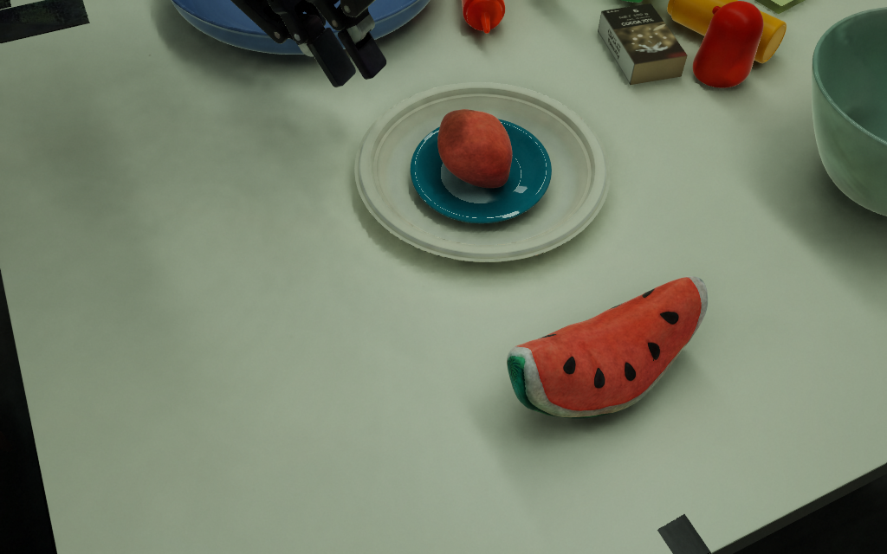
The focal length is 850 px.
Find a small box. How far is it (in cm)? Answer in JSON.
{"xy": [642, 39], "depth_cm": 68.2}
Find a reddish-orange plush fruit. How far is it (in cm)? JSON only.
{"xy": [462, 144], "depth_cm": 56.1}
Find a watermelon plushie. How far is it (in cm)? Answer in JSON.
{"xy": [638, 331], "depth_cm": 47.6}
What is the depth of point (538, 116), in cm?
63.8
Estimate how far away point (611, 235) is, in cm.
57.9
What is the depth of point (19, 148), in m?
0.626
